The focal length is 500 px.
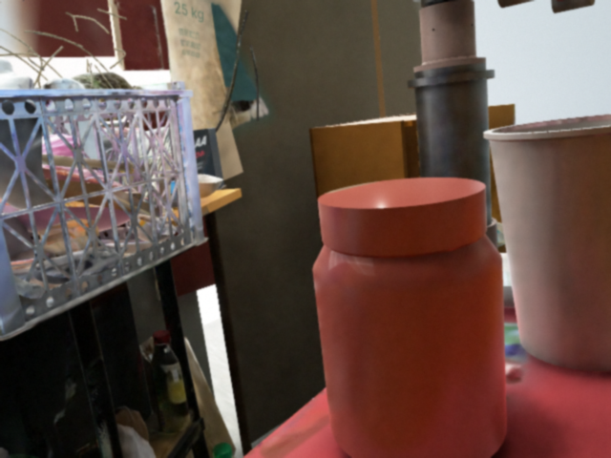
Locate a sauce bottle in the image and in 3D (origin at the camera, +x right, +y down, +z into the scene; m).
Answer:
(165, 399), at (-0.254, 0.310, 0.913)

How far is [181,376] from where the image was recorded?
0.939 m

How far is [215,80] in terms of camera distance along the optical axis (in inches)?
56.78

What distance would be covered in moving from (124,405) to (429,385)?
89.1 cm

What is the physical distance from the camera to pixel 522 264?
19.6 centimetres

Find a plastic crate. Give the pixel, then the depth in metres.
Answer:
(183, 137), 0.635 metres

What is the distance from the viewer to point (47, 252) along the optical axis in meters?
0.502

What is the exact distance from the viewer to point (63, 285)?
479mm

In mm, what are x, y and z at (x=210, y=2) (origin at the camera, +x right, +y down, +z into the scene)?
(-267, -638, 1413)

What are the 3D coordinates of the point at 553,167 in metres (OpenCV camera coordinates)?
(0.085, -0.021, 0.172)

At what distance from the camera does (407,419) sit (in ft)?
0.458

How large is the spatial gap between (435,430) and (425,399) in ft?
0.034

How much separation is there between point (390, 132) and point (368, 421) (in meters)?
1.300

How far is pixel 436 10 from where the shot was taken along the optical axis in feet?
3.001

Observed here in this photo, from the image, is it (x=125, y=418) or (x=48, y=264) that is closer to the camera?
(x=48, y=264)

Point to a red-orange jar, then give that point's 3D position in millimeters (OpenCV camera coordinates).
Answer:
[437,310], at (35, 21, 132)

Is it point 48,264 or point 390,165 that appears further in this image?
point 390,165

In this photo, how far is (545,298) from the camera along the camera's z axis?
0.191 metres

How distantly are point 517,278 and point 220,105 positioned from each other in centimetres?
135.8
